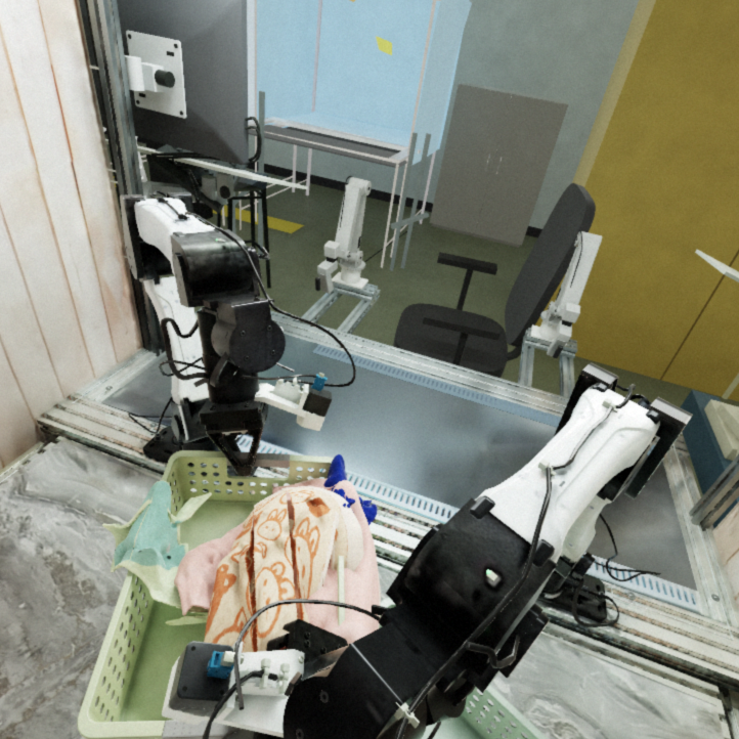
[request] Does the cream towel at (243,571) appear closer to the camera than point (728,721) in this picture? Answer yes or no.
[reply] yes
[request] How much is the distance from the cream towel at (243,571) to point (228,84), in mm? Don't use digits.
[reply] seven hundred seventy-seven millimetres
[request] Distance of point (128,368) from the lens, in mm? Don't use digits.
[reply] one thousand forty-three millimetres
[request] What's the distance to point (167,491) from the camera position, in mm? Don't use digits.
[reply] five hundred thirty-five millimetres
